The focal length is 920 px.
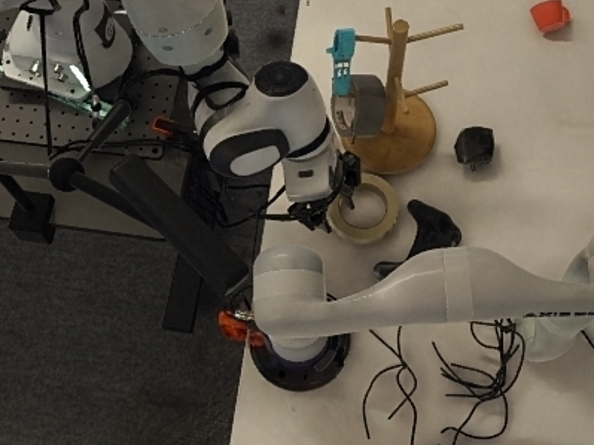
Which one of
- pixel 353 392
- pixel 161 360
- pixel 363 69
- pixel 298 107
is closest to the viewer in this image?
pixel 298 107

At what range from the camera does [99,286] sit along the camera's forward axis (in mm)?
2288

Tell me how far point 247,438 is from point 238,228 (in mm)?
947

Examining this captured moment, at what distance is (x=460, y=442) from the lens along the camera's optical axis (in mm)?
1420

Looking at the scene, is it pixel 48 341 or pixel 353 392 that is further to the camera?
pixel 48 341

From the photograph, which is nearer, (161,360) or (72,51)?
(72,51)

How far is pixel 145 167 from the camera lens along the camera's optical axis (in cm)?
93.4

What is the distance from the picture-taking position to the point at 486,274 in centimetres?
111.6

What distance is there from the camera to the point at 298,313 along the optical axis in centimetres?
113.5

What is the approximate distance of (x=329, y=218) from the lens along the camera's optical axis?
152.3 cm

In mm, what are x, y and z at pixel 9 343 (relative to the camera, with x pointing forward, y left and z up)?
(2251, 692, -289)

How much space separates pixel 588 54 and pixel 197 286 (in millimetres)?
1038

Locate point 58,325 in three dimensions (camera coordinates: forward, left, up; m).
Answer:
(2.260, 0.577, -0.248)

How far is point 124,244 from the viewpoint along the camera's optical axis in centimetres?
232.1

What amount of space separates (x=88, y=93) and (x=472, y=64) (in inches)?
26.60

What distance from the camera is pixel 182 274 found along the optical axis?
2195mm

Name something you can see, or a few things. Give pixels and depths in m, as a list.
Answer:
- beige masking tape [378,234]: 1.506 m
- blue peg [344,54]: 1.290 m
- wooden holder [407,124]: 1.580 m

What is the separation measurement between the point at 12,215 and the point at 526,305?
2.834 ft
